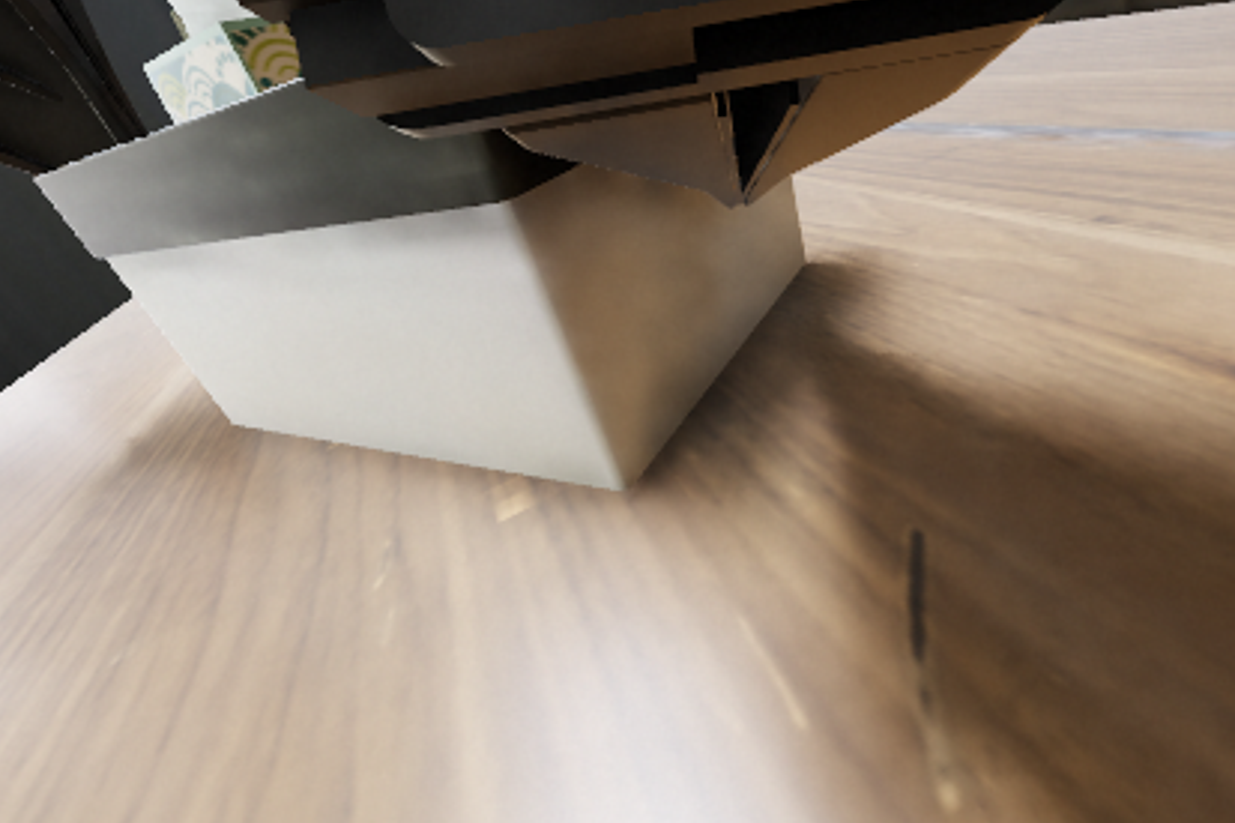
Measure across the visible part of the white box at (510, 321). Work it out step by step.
Actual size ≈ 16.9 cm
Opposite edges: (138, 299), (747, 336)
Apparent size = √((747 − 138)² + (336 − 299)²) = 610 px
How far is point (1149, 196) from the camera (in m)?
0.177
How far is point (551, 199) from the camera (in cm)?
9.9
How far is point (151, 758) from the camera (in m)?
0.094
